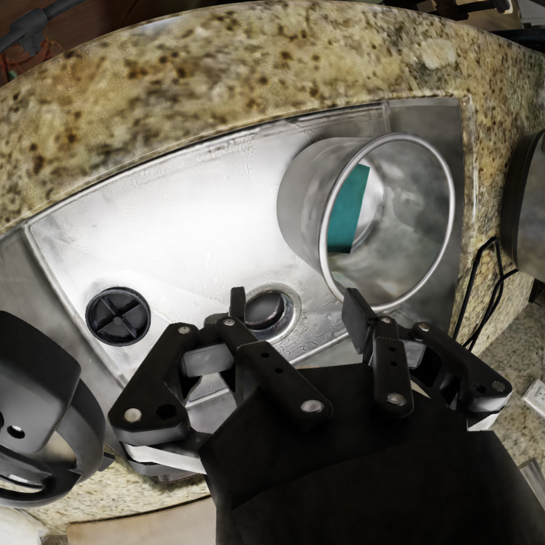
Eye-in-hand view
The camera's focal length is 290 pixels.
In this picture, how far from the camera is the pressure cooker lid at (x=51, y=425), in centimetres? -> 14.0 cm
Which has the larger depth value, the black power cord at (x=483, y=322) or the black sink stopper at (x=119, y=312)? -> The black power cord
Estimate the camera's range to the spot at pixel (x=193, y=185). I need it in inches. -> 12.4 in
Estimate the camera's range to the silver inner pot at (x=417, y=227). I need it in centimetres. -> 35.6 cm
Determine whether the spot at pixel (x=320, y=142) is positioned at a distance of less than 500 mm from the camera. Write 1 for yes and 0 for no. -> 1
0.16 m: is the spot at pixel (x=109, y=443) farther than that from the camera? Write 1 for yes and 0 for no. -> 1
